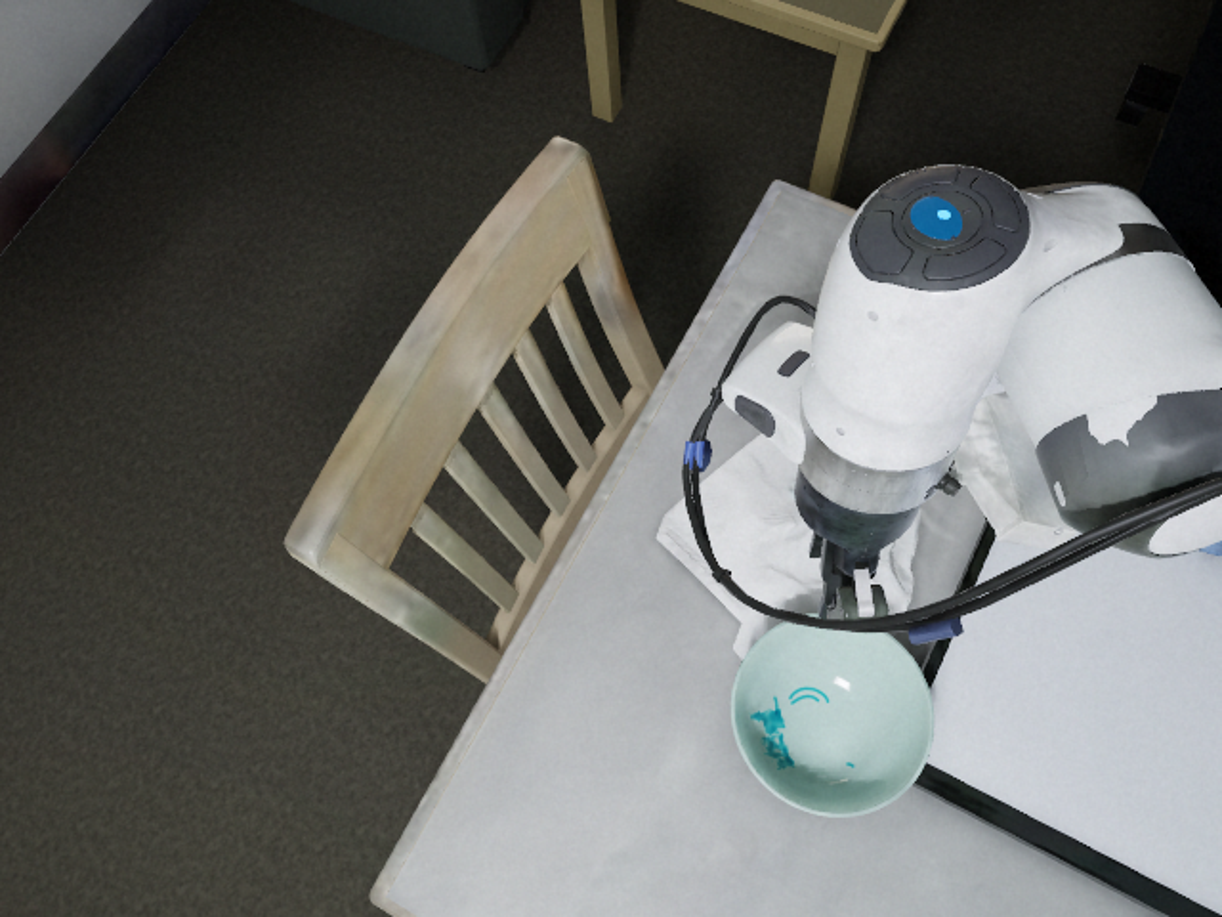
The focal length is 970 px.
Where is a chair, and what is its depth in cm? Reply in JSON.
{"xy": [365, 465], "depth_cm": 75.7}
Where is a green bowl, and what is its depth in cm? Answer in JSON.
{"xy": [867, 742], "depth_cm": 77.8}
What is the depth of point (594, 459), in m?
1.115
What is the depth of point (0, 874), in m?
1.516
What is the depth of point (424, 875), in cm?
77.3
